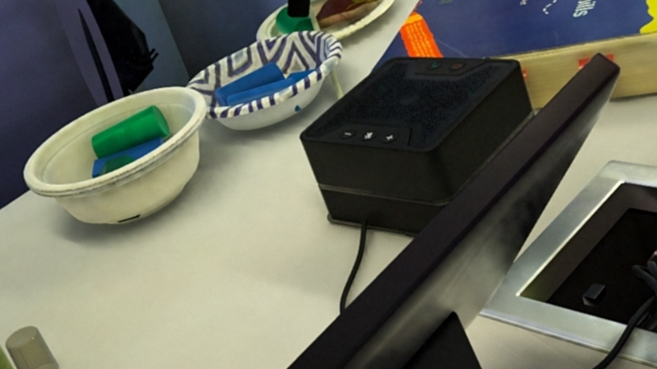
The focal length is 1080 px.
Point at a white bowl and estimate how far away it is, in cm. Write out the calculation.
Pixel: (163, 180)
Opposite edges: (51, 197), (203, 121)
Size in the image = sqrt((203 - 51)**2 + (197 - 121)**2) = 170 px
Physical size ~ 12.8 cm
Distance from the camera = focal length * physical size / size in the image = 1080 * 12.8 / 170 = 81.3 cm
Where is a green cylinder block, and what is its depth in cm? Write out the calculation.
Pixel: (150, 118)
Opposite edges: (94, 153), (164, 118)
Size in the image = sqrt((164 - 94)**2 + (153 - 118)**2) = 78 px
Physical size ~ 6.5 cm
Distance from the camera = focal length * physical size / size in the image = 1080 * 6.5 / 78 = 90.0 cm
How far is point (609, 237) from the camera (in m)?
0.680
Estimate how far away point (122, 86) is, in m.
2.076
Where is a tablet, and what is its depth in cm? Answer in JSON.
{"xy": [398, 339], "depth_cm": 35.2}
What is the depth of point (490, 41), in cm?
83.3
